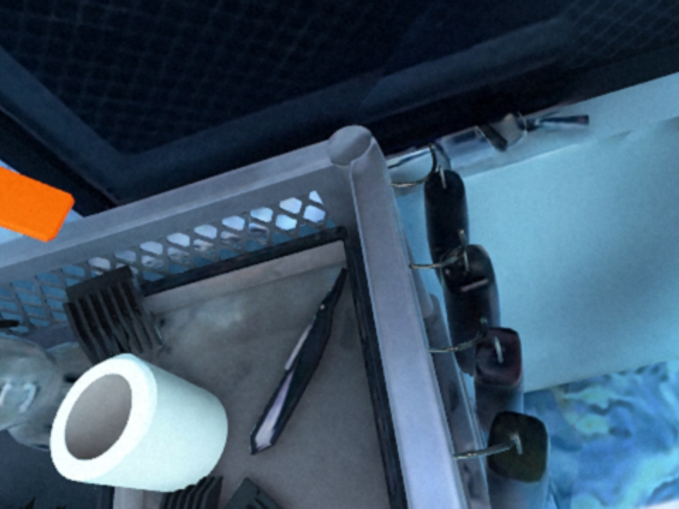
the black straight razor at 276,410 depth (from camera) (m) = 0.322
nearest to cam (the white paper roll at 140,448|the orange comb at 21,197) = orange comb
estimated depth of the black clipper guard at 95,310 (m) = 0.340
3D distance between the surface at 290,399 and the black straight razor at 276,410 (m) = 0.012
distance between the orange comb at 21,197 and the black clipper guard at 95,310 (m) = 0.164
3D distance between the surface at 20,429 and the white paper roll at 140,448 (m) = 0.129
